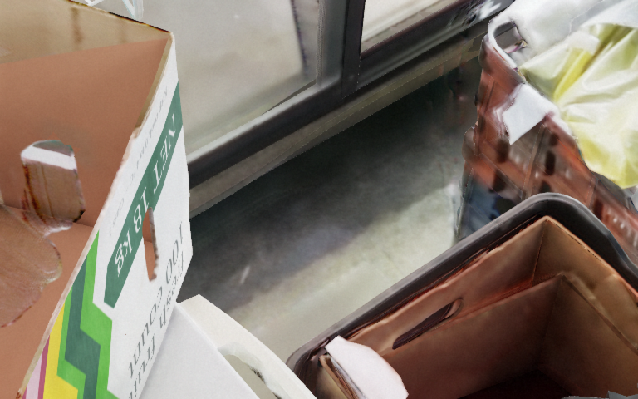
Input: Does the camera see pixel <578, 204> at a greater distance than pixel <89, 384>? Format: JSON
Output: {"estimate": true}
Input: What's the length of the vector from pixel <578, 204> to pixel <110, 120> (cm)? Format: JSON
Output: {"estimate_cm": 54}
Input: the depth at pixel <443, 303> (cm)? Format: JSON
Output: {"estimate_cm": 164}
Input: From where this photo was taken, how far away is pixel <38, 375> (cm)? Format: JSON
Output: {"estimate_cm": 109}
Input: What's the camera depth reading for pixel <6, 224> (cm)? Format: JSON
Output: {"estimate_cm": 151}
